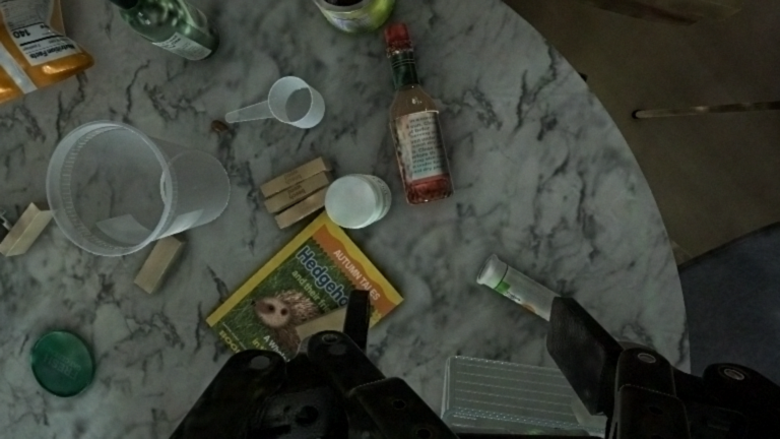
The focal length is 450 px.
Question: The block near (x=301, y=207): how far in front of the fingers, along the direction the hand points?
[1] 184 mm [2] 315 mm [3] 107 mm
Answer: 2

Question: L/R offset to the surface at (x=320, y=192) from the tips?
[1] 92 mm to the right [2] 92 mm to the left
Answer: 2

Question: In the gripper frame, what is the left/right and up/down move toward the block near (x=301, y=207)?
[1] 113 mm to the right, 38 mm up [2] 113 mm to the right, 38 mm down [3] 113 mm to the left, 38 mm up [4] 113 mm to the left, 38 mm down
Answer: 4

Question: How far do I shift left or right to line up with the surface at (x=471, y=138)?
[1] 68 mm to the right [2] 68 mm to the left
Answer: 1

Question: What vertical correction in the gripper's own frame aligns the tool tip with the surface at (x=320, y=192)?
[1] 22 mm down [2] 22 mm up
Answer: 1

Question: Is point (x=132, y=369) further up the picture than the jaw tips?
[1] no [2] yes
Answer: 1

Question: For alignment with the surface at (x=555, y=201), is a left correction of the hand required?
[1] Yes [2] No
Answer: 2

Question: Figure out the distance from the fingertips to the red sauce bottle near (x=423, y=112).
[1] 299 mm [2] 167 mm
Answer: 1

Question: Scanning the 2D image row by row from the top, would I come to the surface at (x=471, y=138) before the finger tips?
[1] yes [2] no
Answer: 1

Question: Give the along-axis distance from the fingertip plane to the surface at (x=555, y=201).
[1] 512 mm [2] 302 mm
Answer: 2

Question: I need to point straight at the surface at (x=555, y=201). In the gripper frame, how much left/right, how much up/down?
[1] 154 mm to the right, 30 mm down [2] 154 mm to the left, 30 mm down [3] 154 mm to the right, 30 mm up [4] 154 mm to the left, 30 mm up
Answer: 1

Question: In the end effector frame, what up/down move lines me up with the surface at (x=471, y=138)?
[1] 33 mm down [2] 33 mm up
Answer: 2

